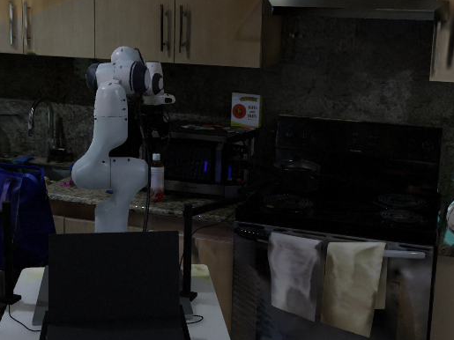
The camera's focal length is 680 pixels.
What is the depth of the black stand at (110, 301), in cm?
176.5
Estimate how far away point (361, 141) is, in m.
2.98
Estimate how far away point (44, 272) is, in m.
2.32
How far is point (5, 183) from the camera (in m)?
2.59
